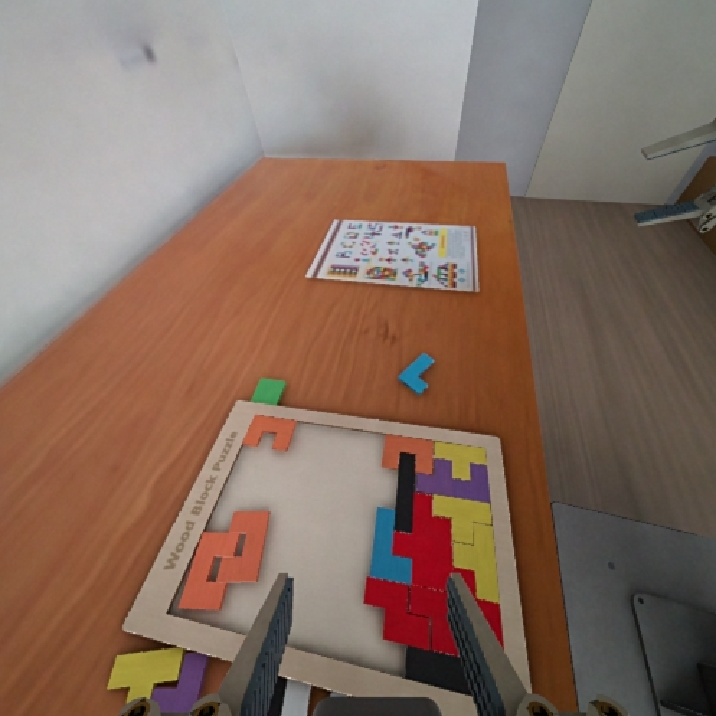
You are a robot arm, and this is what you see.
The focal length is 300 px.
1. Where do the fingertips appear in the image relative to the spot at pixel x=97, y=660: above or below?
Above
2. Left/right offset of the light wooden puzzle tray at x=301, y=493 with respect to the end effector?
Left by 5.6 centimeters
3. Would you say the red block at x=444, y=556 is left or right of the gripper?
Right
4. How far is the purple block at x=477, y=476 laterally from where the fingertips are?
Right by 9.4 centimeters
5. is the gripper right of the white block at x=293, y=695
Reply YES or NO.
YES
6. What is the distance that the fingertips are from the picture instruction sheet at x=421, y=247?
43.8 centimeters
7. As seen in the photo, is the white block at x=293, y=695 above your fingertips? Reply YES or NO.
NO
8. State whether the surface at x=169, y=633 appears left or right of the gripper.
Left
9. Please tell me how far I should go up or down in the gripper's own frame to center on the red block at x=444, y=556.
Down by 3.5 centimeters
